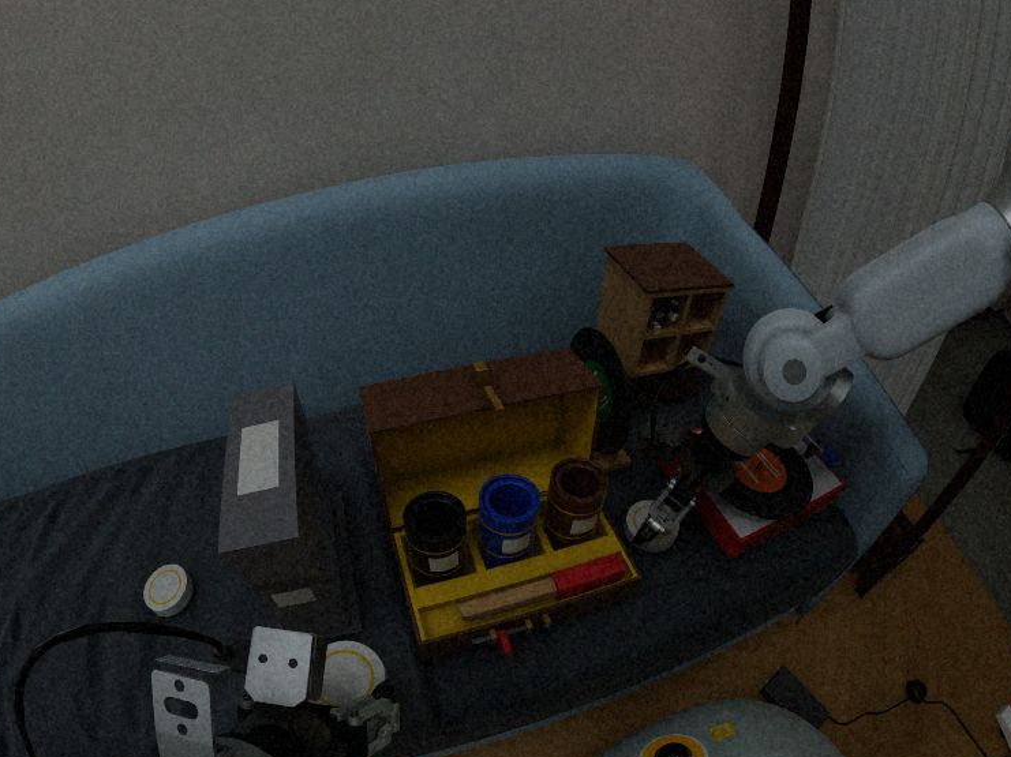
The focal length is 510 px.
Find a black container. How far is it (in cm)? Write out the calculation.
Location: (435, 561)
Endpoints: (429, 491), (446, 579)
Apparent size = √((446 - 429)² + (579 - 491)²) = 90 px
Real size ≈ 9.8 cm
Distance from the camera = focal length × real size / apparent size = 510 × 9.8 / 90 = 55.5 cm
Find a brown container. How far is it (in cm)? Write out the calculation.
Location: (560, 527)
Endpoints: (545, 500), (601, 510)
Apparent size = √((601 - 545)² + (510 - 500)²) = 57 px
Real size ≈ 6.3 cm
Distance from the camera = focal length × real size / apparent size = 510 × 6.3 / 57 = 56.4 cm
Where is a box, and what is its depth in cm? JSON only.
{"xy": [326, 618], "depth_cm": 50.8}
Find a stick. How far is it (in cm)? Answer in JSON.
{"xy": [614, 568], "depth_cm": 52.7}
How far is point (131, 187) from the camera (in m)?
0.655
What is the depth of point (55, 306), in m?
0.646
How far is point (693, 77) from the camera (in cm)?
76.2
